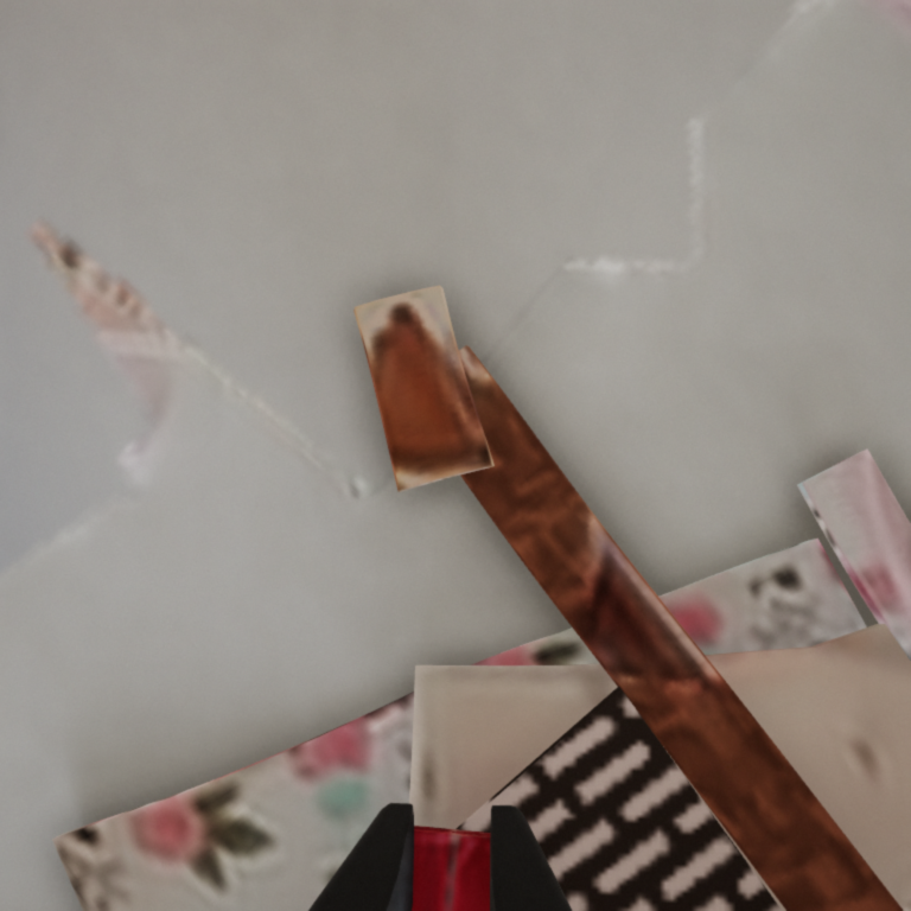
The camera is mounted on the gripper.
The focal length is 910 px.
Fingertips: closer than 0.07 m to the brown patterned fabric seen at 651,817?
A) No
B) Yes
Answer:
B)
